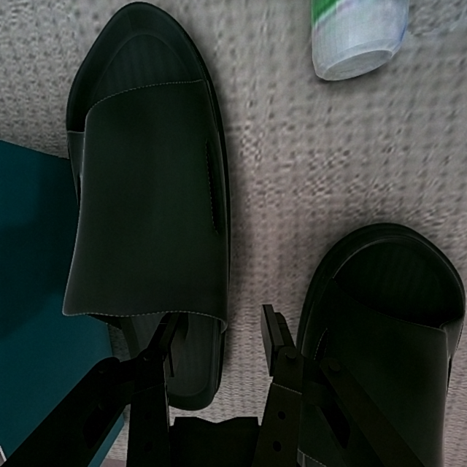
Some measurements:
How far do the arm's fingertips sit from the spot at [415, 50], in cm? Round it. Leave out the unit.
20
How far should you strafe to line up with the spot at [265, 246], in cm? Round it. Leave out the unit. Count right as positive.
+3
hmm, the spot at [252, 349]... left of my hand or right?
right
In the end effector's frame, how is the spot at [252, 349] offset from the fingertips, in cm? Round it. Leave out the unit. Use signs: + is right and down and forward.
+2, +7, +4
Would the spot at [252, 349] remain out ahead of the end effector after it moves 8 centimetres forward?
no
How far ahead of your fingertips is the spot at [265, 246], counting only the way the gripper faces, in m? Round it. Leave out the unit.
0.04
